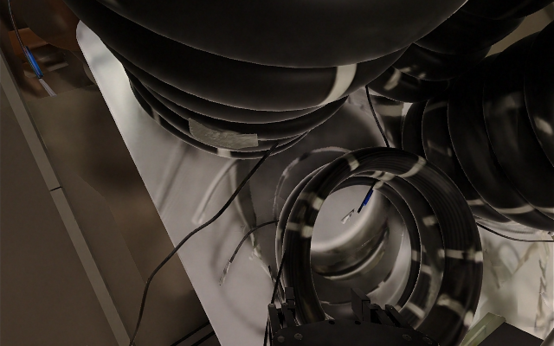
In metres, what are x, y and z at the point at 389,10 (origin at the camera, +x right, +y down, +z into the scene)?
(0.045, -0.065, 0.073)

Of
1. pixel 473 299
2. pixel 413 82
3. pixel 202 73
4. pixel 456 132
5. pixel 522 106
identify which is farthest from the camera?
pixel 413 82

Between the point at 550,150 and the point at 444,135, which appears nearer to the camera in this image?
the point at 550,150

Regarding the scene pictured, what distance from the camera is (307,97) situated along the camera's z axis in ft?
0.400

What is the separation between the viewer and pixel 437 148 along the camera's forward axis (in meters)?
0.322

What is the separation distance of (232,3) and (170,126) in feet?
0.783

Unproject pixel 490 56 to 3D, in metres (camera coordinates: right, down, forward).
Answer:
(0.354, -0.193, 0.305)

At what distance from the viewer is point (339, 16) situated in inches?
2.73

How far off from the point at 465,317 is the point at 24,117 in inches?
63.00

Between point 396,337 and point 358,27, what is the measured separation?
0.156m

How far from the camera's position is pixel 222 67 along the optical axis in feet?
0.325

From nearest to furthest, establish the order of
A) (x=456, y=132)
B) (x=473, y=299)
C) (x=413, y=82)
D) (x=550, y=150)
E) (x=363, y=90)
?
(x=550, y=150)
(x=473, y=299)
(x=456, y=132)
(x=413, y=82)
(x=363, y=90)

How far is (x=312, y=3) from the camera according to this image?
0.064 meters

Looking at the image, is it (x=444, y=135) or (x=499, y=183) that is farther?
(x=444, y=135)

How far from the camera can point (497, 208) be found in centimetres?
28.4

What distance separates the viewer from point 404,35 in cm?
9.0

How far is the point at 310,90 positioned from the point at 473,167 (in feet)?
1.052

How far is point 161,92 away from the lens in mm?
159

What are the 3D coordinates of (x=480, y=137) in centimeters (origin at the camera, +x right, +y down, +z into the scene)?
(29.2, -5.2, 26.4)

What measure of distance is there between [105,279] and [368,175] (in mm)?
1172

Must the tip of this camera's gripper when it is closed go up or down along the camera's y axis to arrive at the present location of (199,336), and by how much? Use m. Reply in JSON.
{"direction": "down", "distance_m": 0.573}

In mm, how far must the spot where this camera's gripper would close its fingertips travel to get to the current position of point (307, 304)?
49

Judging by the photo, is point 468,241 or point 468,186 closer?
point 468,241

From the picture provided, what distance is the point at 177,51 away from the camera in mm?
95

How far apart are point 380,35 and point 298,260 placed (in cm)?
20.4

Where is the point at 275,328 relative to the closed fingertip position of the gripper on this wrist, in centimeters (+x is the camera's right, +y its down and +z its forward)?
(-4.1, -1.5, -4.8)

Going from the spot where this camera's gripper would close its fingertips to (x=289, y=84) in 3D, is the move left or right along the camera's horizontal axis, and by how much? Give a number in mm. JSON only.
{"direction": "left", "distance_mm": 33}
